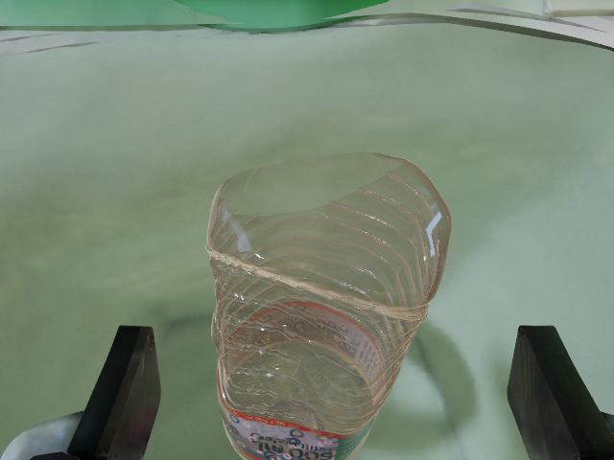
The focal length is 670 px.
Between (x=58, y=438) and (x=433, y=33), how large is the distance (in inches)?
4.39

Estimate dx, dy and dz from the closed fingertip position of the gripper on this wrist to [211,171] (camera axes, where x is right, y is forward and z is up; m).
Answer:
(-0.030, 0.010, 0.038)

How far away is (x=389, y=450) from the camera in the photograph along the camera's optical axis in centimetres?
33.1

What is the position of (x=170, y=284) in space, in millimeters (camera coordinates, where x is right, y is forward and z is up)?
(-60, 294, -24)

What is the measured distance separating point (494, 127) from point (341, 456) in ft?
0.49

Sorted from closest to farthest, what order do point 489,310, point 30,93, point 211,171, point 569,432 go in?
point 569,432
point 30,93
point 211,171
point 489,310

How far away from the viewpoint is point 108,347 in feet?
1.00

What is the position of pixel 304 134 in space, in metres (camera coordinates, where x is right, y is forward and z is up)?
(-0.001, 0.166, 0.024)

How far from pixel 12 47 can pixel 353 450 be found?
0.20 metres

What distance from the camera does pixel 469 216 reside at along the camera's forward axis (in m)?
0.25

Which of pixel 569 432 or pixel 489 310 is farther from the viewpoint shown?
pixel 489 310

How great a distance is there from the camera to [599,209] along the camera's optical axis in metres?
0.19

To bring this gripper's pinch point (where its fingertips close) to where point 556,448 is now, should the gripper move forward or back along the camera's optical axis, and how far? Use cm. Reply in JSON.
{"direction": "back", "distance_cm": 3.6}

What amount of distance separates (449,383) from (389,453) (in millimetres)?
45

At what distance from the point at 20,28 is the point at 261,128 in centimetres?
5.6

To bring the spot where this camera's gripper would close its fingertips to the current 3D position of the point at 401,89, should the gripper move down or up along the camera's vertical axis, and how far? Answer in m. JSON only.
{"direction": "up", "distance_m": 0.057}

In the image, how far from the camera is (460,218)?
25.7cm

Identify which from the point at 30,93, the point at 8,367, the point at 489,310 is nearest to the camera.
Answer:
the point at 30,93

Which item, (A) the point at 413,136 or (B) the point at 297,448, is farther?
(B) the point at 297,448

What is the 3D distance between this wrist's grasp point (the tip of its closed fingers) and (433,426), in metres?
0.20

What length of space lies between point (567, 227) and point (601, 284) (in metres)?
0.02

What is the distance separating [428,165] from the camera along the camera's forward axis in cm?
19.7

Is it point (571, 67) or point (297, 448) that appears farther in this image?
point (297, 448)

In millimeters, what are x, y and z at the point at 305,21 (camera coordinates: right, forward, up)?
(0, 147, 46)

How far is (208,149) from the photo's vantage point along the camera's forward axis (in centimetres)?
16.3

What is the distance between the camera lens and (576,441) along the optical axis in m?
0.12

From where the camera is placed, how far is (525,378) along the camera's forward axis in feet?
0.46
